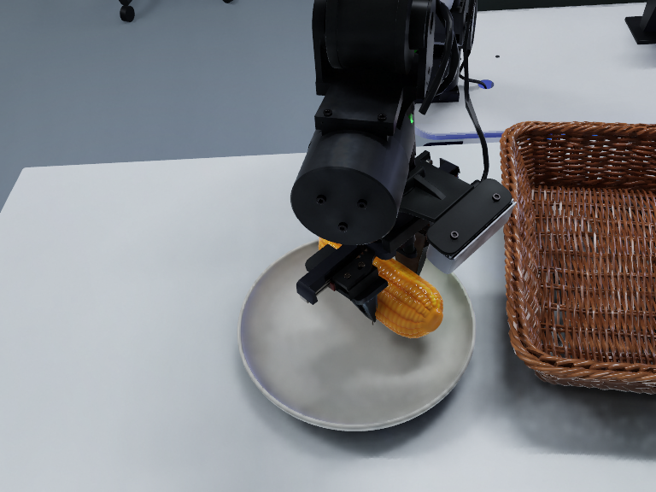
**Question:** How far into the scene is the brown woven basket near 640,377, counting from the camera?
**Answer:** Around 0.467 m

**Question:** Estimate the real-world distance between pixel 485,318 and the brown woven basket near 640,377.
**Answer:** Around 0.146 m

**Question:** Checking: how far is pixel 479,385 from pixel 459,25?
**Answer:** Around 0.379 m

